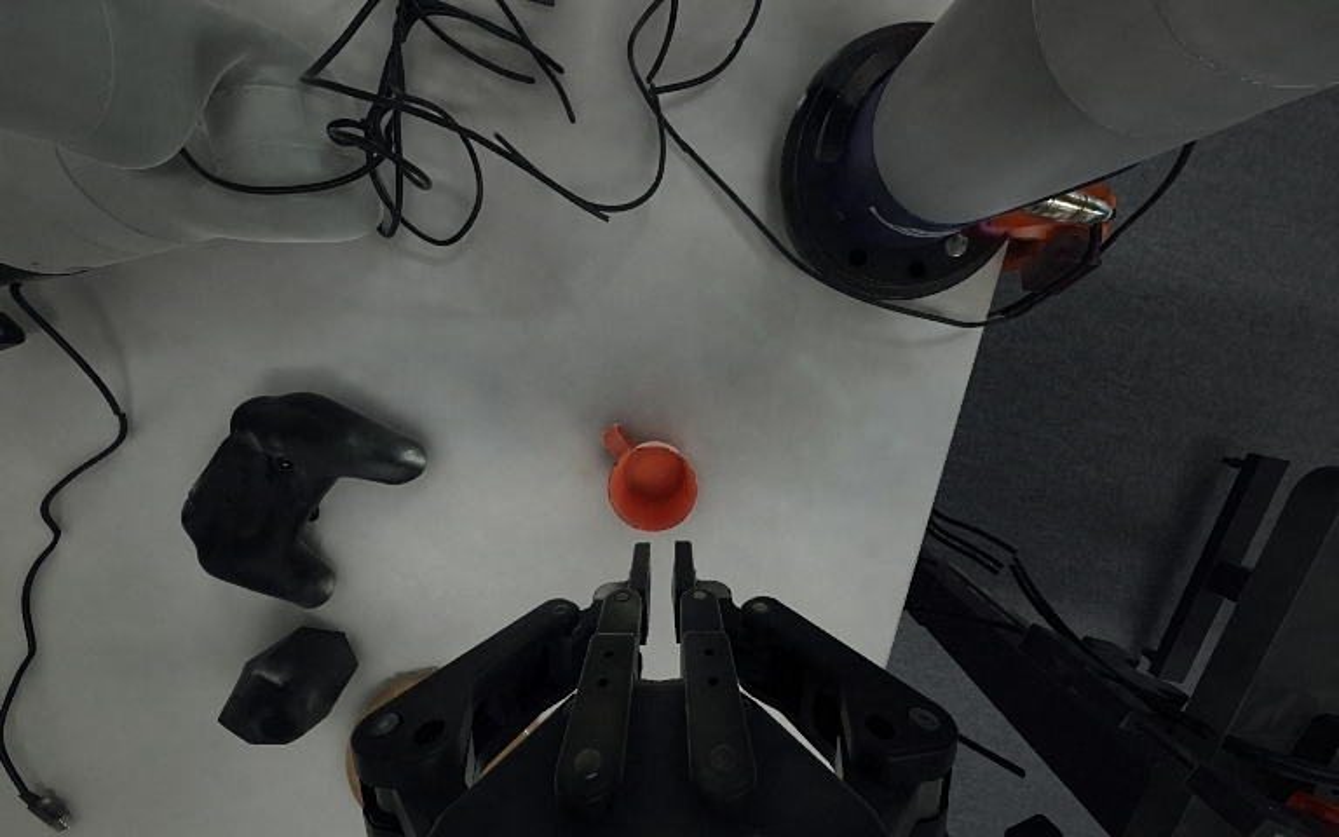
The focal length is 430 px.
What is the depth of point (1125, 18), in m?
0.11
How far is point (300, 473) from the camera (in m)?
0.27
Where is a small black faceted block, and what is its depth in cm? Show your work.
Pixel: (297, 687)
Edge pixels: (249, 659), (331, 709)
Span in the image = √((331 − 249)² + (709 − 659)²) = 96 px
Actual span ≈ 6.8 cm
Distance = focal length × actual span / span in the image = 430 × 6.8 / 96 = 30.5 cm
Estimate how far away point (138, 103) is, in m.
0.16
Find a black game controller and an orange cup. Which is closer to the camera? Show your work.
Black game controller: pixel (232, 525), depth ≈ 27.4 cm
Orange cup: pixel (652, 473), depth ≈ 31.5 cm
Comparison: 27.4 < 31.5
Closer: black game controller
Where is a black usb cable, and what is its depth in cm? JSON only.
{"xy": [47, 806], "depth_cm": 35.7}
